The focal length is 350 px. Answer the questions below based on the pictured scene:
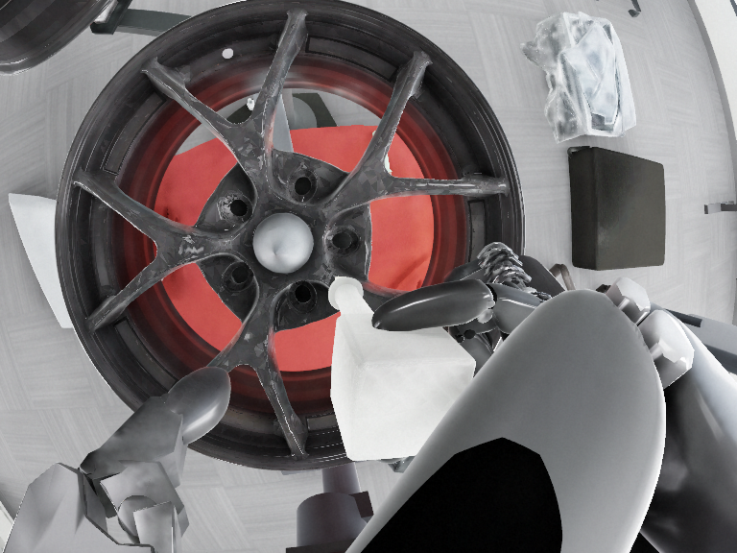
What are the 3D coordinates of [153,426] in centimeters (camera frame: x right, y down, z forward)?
(-5.6, 3.9, 7.2)

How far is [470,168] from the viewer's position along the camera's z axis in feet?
1.054

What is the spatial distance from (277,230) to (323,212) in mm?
49

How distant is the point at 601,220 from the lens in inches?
50.05

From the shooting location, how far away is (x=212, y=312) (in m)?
1.046

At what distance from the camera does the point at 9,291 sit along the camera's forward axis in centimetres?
103.9

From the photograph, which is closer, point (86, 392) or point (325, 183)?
point (325, 183)

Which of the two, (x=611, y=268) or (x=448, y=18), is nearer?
(x=448, y=18)

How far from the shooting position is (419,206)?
3.586ft

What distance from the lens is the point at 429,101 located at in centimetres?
30.3

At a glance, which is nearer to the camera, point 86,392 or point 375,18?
point 375,18

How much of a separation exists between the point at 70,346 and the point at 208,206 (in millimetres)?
1517

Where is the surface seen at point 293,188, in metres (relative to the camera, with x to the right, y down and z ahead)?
(-0.072, -0.083, 0.318)

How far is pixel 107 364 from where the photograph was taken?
0.262 meters

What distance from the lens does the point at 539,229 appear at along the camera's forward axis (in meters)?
1.422

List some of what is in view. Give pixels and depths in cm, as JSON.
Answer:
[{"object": "crumpled plastic container", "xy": [581, 84], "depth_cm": 112.7}, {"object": "black wheel", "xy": [271, 38], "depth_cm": 26.3}, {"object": "black case", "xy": [630, 206], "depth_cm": 129.8}]

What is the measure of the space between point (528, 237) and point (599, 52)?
0.950 metres

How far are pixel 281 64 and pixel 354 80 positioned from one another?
11.8 centimetres
